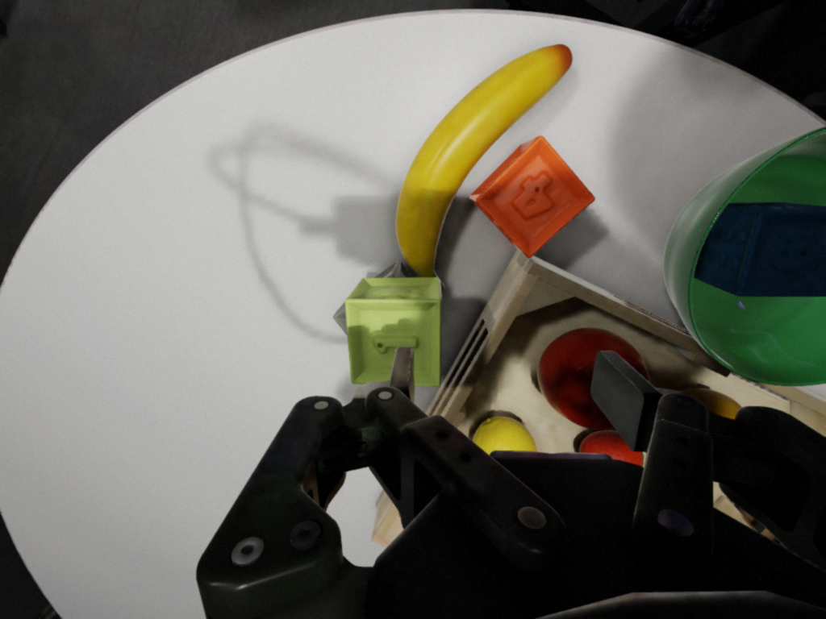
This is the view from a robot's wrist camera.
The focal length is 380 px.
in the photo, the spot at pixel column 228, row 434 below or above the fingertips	below
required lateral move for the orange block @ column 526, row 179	right
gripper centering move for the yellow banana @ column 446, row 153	left: 20 mm, then up: 92 mm
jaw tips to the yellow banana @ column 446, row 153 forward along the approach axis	116 mm
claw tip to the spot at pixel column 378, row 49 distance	233 mm
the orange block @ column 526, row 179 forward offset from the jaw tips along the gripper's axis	100 mm
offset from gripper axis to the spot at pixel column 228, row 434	left: 227 mm, then down: 163 mm
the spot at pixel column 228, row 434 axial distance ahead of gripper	160 mm
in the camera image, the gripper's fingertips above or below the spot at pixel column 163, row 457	above
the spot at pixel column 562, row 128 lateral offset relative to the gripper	right: 64 mm
